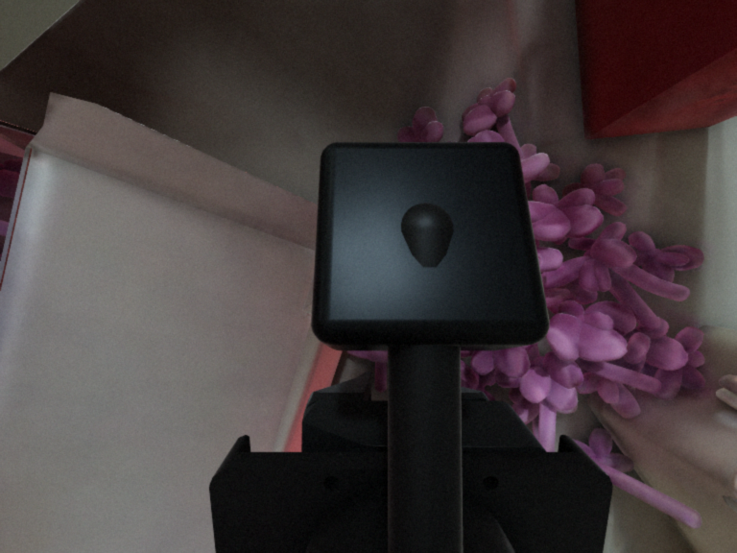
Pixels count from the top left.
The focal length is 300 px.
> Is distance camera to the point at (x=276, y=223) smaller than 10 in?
yes
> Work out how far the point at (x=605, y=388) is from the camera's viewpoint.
I'd say 168 mm.
